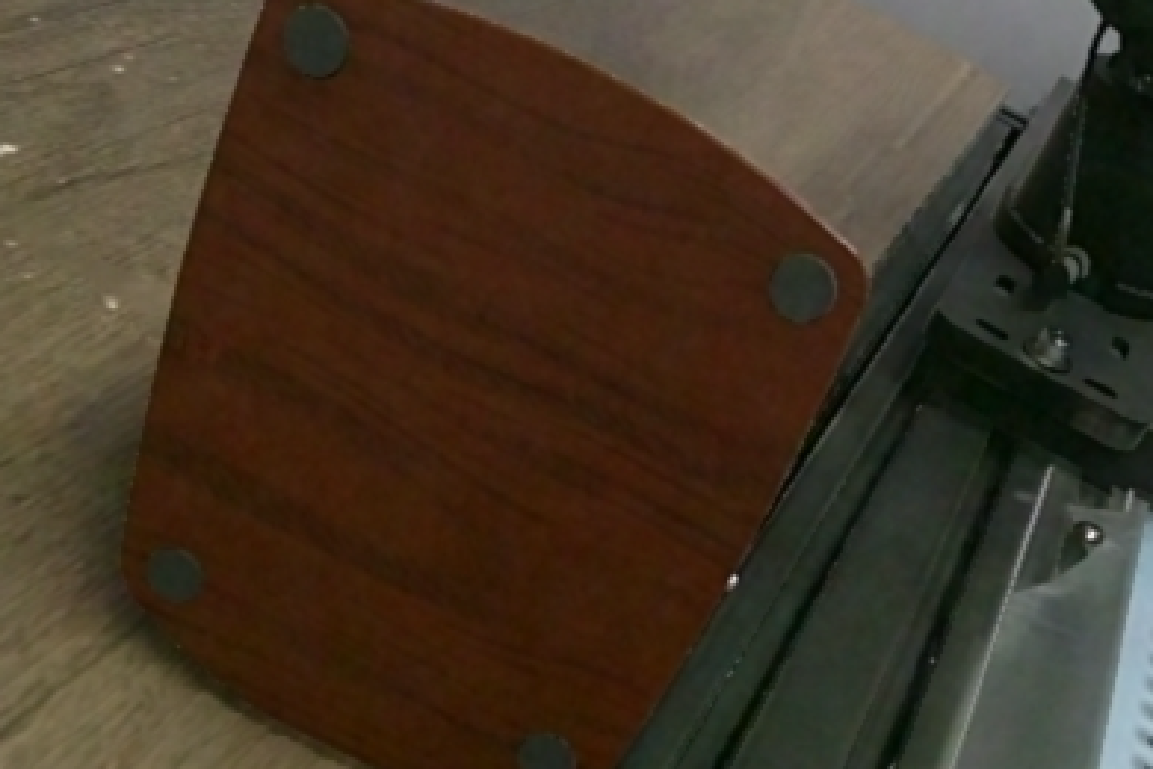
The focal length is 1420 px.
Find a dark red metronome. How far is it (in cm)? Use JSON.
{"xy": [400, 474], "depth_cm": 21.5}
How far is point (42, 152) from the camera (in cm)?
33.5
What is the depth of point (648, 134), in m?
0.191
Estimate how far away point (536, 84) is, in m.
0.191
